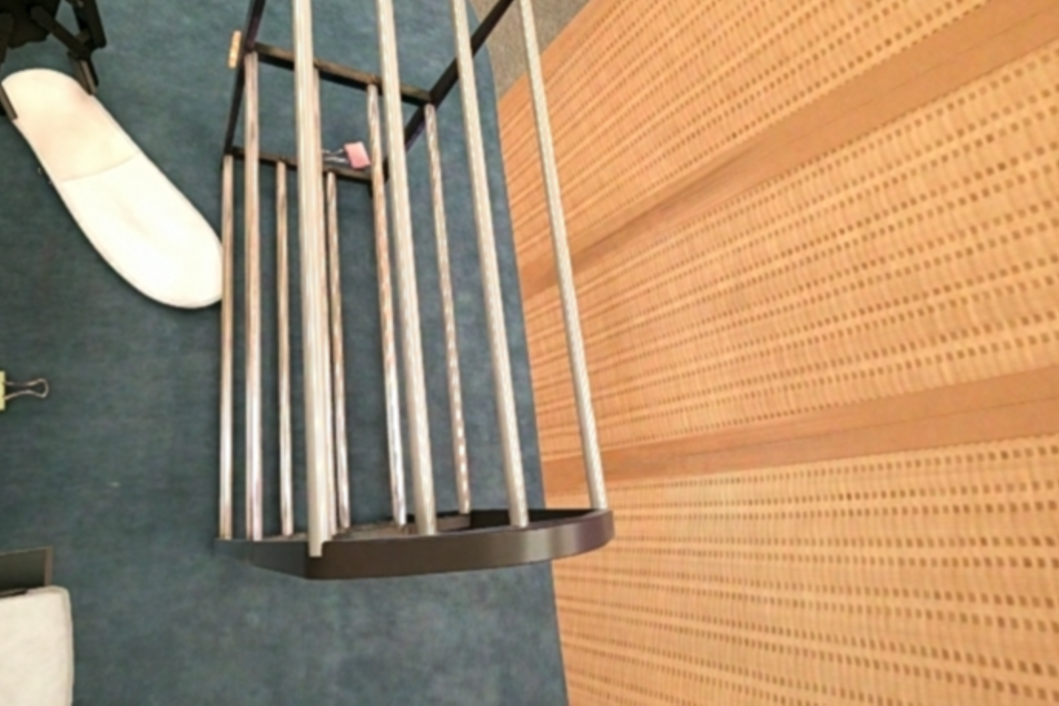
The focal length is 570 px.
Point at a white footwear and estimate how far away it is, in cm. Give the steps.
Location: (91, 148)
Endpoints: (8, 77), (212, 303)
Span in pixels = sqrt((212 - 8)^2 + (303 - 77)^2) = 304 px
Physical span: about 29.1 cm
Depth = focal length * physical span / span in pixels = 570 * 29.1 / 304 = 54.6 cm
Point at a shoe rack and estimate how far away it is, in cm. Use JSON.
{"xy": [503, 546], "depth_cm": 23.0}
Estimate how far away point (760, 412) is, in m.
0.823
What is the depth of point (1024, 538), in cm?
55.5
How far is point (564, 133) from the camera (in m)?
1.045
